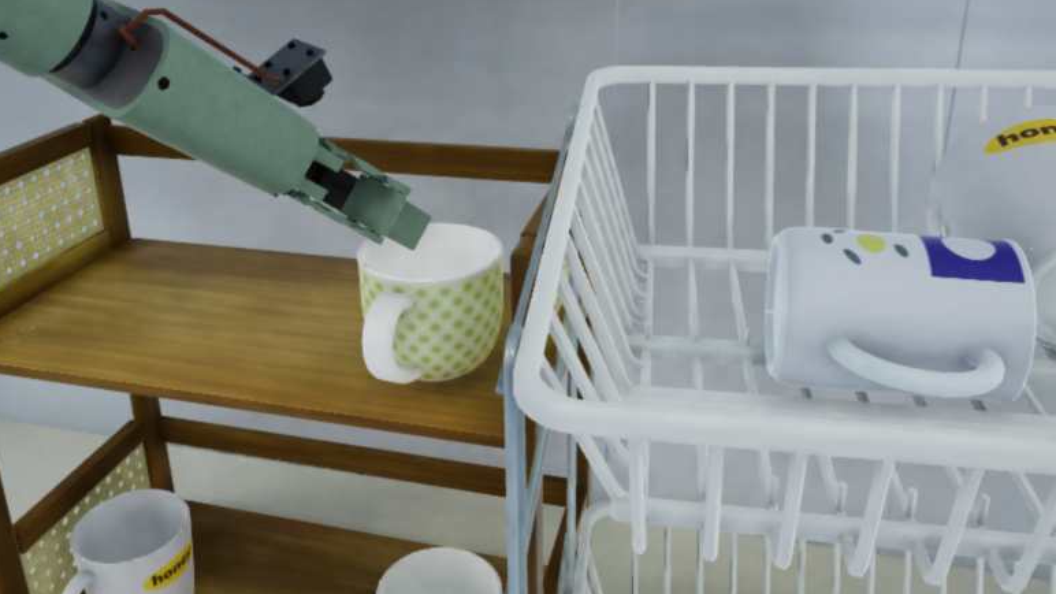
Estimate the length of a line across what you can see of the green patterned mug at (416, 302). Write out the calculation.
True size ~ 8.0 cm
Opposite edges: (362, 305), (503, 299)
Size in the image = sqrt((503 - 362)**2 + (305 - 299)**2) = 141 px
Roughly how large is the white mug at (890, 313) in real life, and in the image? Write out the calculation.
True size ~ 10.2 cm
Opposite edges: (764, 305), (1036, 323)
Size in the image = sqrt((1036 - 764)**2 + (323 - 305)**2) = 273 px
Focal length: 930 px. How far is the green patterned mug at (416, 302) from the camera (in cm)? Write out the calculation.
Distance = focal length * true size / size in the image = 930 * 8.0 / 141 = 52.8 cm
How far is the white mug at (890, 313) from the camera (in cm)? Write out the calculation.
Distance = focal length * true size / size in the image = 930 * 10.2 / 273 = 34.7 cm
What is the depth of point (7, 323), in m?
0.62
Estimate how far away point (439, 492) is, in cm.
87.3
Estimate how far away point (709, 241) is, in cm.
72.7
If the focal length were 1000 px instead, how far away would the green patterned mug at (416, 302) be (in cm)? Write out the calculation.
Distance = focal length * true size / size in the image = 1000 * 8.0 / 141 = 56.7 cm
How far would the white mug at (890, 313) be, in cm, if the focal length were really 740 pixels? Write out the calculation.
Distance = focal length * true size / size in the image = 740 * 10.2 / 273 = 27.6 cm
